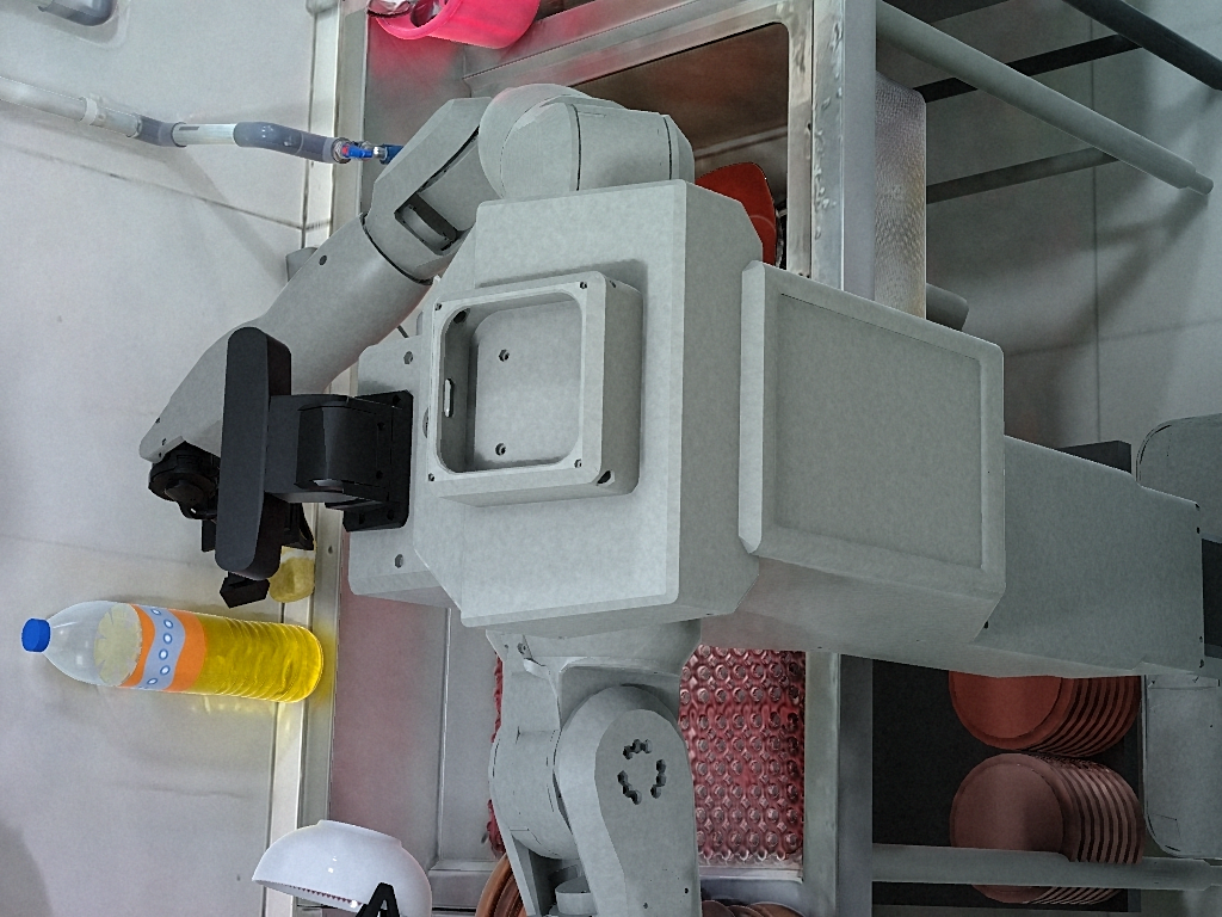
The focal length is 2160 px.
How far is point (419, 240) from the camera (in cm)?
200.3
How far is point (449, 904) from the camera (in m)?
2.341
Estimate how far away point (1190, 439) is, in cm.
248.1
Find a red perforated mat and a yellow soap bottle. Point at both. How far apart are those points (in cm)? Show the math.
Red perforated mat: pixel (748, 773), depth ≈ 210.0 cm
Yellow soap bottle: pixel (166, 644), depth ≈ 215.4 cm
Difference in the image plane ≈ 59.1 cm
Depth difference = 215.4 - 210.0 = 5.4 cm
Total distance = sqrt(difference in the image plane^2 + depth difference^2) = sqrt(59.1^2 + 5.4^2) = 59.3 cm
